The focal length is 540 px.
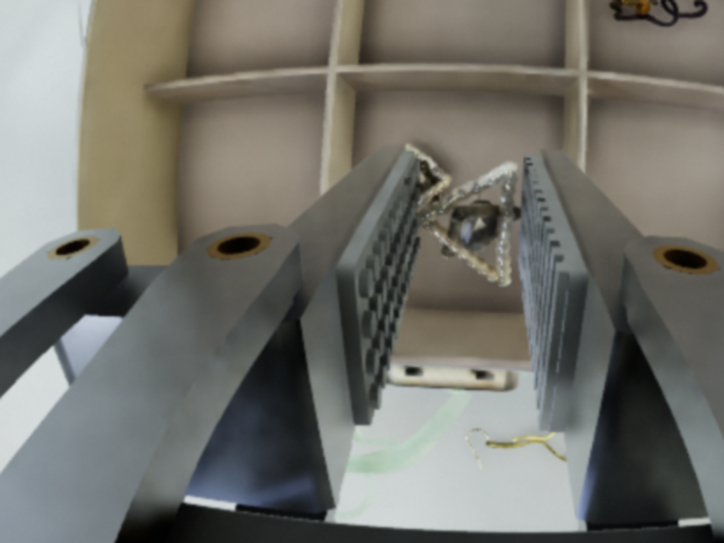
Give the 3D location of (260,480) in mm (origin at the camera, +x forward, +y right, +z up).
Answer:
(54, -11, -21)

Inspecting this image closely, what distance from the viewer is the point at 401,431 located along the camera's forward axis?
206 mm

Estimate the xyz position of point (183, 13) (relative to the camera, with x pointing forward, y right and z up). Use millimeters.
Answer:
(192, -74, 100)

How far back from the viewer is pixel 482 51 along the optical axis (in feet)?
0.582

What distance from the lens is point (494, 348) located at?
0.448 feet

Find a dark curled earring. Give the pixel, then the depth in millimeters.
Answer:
(638, 2), 158 millimeters

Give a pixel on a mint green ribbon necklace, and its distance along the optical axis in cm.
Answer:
(436, 427), 19.5 cm

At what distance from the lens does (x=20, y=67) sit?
229mm

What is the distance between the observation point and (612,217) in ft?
0.206

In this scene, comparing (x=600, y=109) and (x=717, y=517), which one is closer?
(x=717, y=517)

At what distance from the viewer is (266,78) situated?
6.57 inches

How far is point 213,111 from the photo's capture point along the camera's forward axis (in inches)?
7.89

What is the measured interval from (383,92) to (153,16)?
89 millimetres

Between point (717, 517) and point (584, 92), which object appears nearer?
point (717, 517)

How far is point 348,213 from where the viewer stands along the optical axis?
0.223 ft

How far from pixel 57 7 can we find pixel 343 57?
6.63 inches

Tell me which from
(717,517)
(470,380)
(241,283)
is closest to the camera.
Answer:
(717,517)

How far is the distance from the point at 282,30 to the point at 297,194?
0.206 ft

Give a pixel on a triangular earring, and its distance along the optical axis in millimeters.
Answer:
(480,232), 100 millimeters

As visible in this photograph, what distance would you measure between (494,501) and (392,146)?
161 mm
